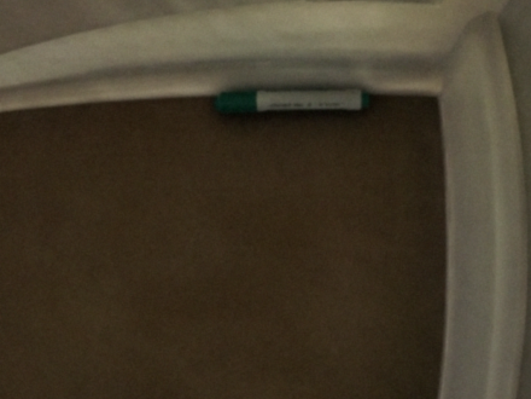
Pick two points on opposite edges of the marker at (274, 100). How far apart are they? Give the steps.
Real size ≈ 12.3 cm
Edge pixels: (213, 102), (369, 99)
Apparent size = √((369 − 213)² + (102 − 99)²) = 156 px
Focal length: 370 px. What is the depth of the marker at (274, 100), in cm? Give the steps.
Distance from the camera = focal length × real size ÷ apparent size = 370 × 12.3 ÷ 156 = 29.2 cm
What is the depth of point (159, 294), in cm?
28.2
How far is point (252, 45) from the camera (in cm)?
26.8
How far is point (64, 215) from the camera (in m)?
0.302
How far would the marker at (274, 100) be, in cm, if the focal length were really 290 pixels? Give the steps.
Distance from the camera = focal length × real size ÷ apparent size = 290 × 12.3 ÷ 156 = 22.9 cm
